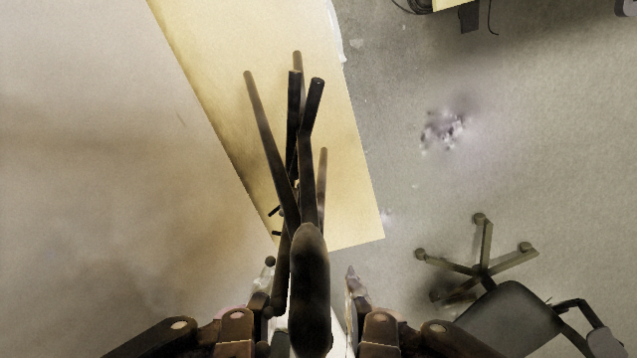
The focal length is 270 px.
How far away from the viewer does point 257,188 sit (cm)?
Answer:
39.5 centimeters
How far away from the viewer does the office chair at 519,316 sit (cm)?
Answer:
114.6 centimeters
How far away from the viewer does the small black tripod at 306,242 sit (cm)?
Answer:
11.7 centimeters
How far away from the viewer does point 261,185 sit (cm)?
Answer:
39.3 centimeters
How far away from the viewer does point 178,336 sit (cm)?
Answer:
8.8 centimeters
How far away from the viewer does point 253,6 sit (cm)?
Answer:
30.0 centimeters
